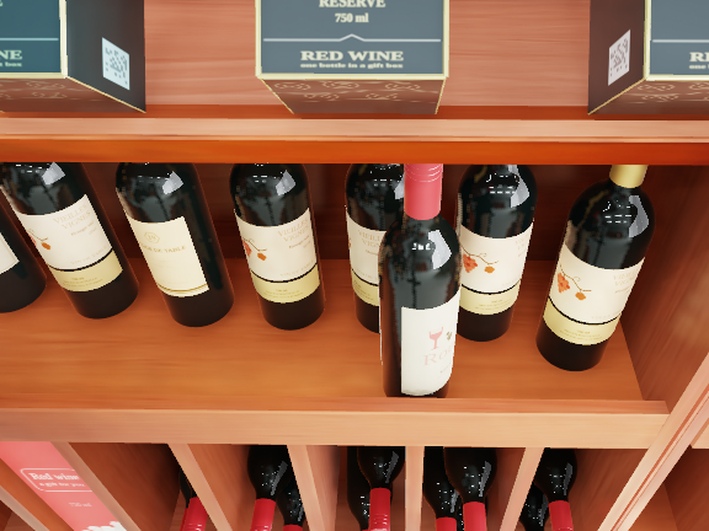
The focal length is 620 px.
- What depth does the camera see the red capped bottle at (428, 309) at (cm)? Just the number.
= 50
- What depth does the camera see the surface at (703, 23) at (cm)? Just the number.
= 29
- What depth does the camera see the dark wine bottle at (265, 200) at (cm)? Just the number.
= 56
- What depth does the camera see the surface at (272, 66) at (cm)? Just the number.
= 31
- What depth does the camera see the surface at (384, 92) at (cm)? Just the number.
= 34
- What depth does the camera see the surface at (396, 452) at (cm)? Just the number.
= 85
